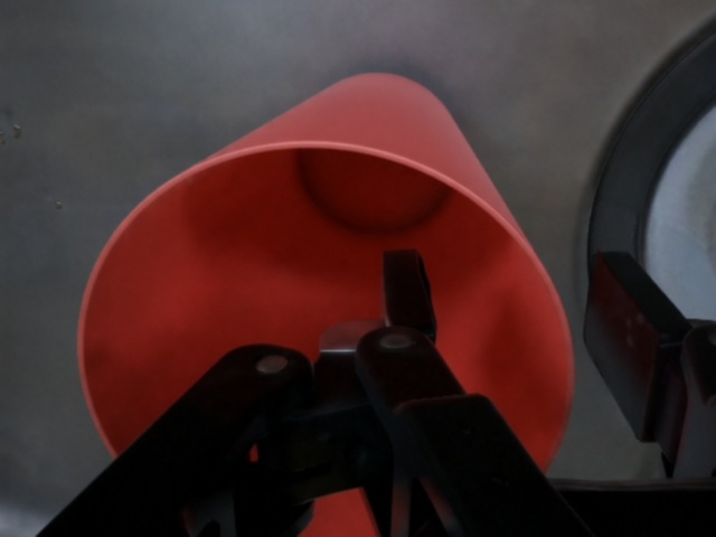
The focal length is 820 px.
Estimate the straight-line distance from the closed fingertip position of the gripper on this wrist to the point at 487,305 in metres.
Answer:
0.037

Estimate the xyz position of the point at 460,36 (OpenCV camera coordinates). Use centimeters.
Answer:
(3.4, -7.7, 27.1)

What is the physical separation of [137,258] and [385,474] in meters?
0.068

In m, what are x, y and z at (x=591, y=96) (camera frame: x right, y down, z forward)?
(0.078, -0.058, 0.274)

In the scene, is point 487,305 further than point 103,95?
No

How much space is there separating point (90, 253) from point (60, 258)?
0.012 m

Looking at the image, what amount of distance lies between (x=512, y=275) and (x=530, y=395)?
3.4 cm

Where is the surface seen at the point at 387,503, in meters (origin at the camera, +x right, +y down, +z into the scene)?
(0.004, 0.035, 0.122)

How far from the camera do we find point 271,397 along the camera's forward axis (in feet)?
0.359

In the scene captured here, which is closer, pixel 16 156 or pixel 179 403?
pixel 179 403

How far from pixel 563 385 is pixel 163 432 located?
7.4 cm

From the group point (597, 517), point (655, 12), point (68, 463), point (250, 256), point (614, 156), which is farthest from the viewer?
point (68, 463)

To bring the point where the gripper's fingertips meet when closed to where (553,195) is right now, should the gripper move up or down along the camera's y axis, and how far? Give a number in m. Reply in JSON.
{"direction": "up", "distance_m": 0.031}

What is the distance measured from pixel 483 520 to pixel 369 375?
1.49 inches

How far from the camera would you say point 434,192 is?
0.287 metres

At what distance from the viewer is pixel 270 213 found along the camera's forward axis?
0.254 m

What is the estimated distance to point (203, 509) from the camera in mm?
95

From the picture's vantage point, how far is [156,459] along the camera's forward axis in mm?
96

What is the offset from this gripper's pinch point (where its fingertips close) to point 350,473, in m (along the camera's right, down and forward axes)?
(-0.030, 0.026, -0.048)

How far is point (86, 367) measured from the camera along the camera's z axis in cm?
14.9

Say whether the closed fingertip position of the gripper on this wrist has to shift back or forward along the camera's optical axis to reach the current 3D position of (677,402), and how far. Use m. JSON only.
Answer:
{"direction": "back", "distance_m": 0.042}

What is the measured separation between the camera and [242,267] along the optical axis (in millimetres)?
227

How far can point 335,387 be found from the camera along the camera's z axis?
12.1 cm

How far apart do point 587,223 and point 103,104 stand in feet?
0.586

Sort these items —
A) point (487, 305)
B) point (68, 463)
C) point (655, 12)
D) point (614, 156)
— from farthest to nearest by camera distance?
point (68, 463)
point (614, 156)
point (655, 12)
point (487, 305)

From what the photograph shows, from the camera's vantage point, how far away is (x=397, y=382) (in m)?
0.111
